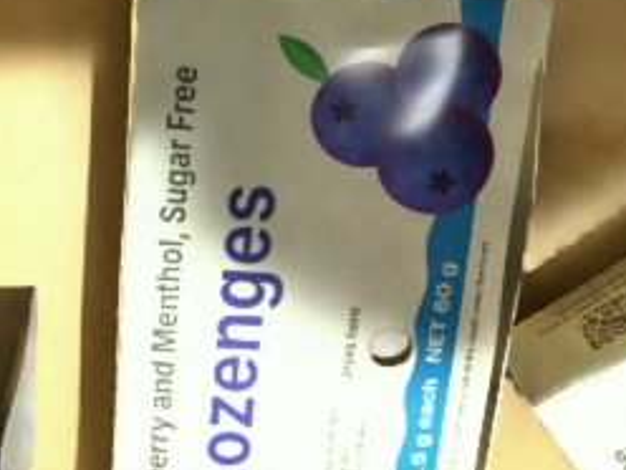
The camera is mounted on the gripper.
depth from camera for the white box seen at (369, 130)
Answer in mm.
221mm
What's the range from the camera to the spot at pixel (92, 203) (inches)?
10.0in
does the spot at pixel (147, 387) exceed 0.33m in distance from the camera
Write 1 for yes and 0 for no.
0
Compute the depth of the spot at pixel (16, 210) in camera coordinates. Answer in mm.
252mm
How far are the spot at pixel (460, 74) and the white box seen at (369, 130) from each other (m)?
0.017m
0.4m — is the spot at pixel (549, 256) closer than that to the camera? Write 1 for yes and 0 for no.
1
